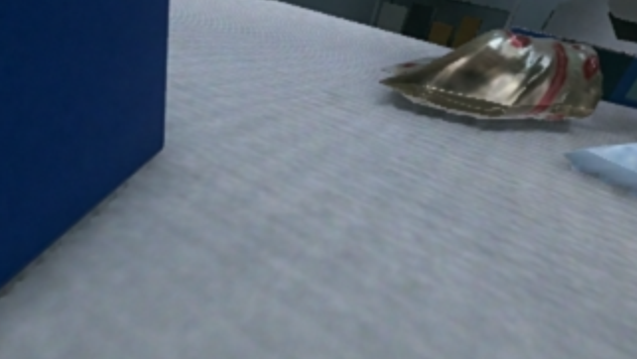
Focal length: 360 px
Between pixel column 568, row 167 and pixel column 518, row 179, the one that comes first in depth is pixel column 518, row 179.
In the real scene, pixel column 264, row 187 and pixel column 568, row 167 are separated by 0.13 metres, point to point.
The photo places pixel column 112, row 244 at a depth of 0.05 metres.
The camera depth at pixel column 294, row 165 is 0.09 metres.
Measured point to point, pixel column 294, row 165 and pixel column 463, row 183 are 0.05 metres apart.
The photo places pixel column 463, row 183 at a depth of 0.11 metres.
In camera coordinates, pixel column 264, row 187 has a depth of 0.08 metres.
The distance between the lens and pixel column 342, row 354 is 0.05 metres.
